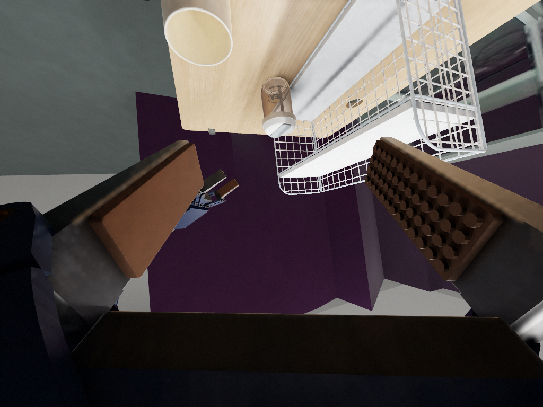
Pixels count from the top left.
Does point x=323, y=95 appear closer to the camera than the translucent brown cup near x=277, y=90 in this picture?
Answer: no
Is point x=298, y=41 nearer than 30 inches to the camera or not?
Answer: yes
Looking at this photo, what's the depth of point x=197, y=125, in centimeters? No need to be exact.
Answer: Seen from the camera, point x=197, y=125 lies at a depth of 62 centimeters.
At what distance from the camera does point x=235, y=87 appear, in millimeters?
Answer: The camera sees point x=235, y=87 at a depth of 463 millimeters.
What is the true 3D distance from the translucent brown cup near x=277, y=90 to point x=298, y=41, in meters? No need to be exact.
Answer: Going straight from the translucent brown cup near x=277, y=90 to point x=298, y=41 covers 0.10 meters.
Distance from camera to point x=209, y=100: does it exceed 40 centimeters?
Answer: yes
